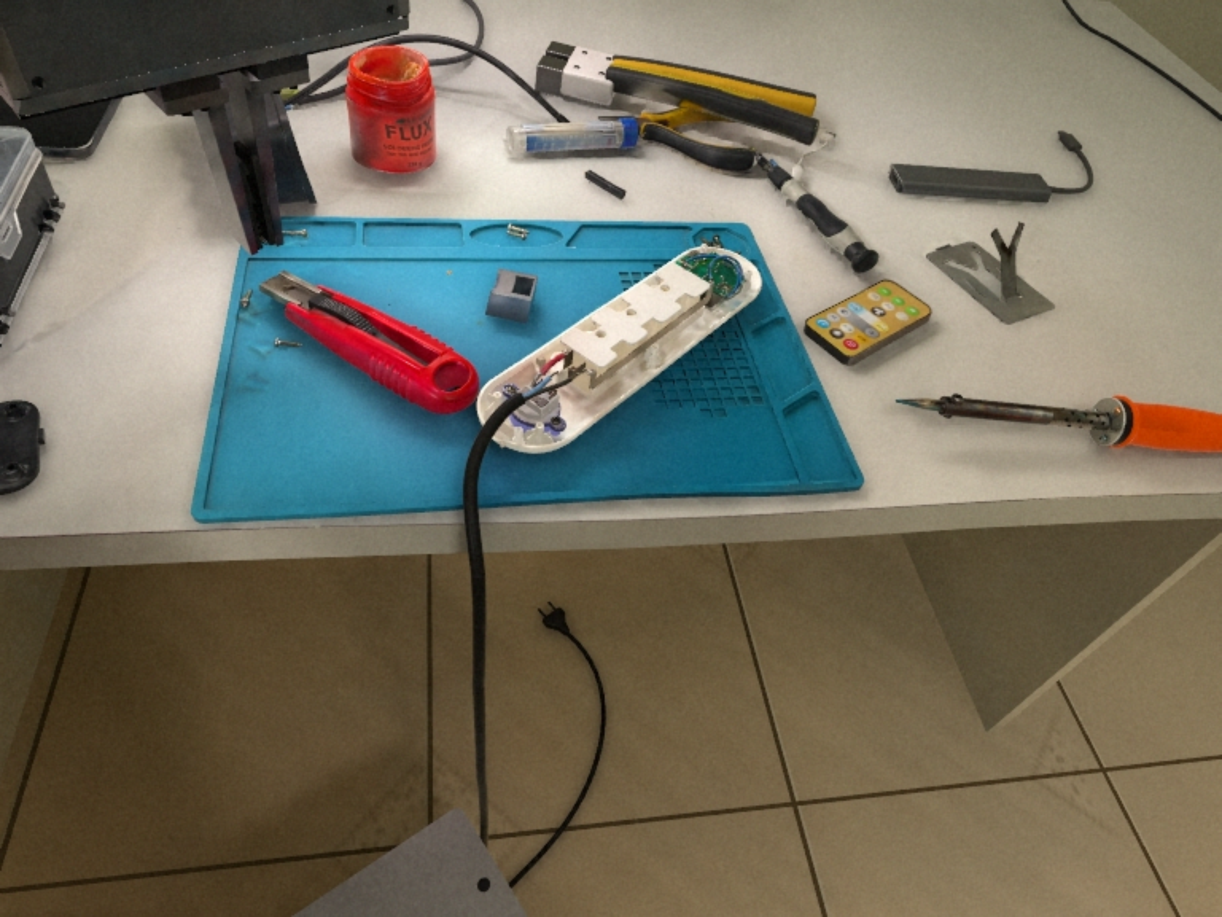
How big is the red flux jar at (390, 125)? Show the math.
Real size ~ 8.0 cm
Opposite edges: (389, 46), (392, 173)
Size in pixels = sqrt((392 - 389)**2 + (173 - 46)**2) = 127 px
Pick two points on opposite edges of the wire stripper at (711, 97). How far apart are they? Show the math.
Real size ~ 22.1 cm
Opposite edges: (537, 63), (819, 119)
Size in pixels = sqrt((819 - 537)**2 + (119 - 63)**2) = 288 px
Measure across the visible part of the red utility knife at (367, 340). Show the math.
Real size ~ 3.3 cm
Opposite edges: (353, 365), (384, 313)
Size in pixels = sqrt((384 - 353)**2 + (365 - 313)**2) = 61 px
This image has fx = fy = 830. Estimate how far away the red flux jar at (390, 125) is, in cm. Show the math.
Depth = focal length * real size / size in pixels = 830 * 8.0 / 127 = 52.3 cm
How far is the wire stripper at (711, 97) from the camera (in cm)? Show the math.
Depth = focal length * real size / size in pixels = 830 * 22.1 / 288 = 63.7 cm
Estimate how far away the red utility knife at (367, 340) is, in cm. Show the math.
Depth = focal length * real size / size in pixels = 830 * 3.3 / 61 = 44.9 cm
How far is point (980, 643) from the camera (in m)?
1.206
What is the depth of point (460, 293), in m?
0.492
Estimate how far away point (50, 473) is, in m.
0.380
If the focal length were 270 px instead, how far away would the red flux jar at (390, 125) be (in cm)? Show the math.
Depth = focal length * real size / size in pixels = 270 * 8.0 / 127 = 17.0 cm
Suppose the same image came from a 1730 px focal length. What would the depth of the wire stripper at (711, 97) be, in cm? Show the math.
Depth = focal length * real size / size in pixels = 1730 * 22.1 / 288 = 132.8 cm
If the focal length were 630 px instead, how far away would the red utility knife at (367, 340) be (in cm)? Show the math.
Depth = focal length * real size / size in pixels = 630 * 3.3 / 61 = 34.1 cm
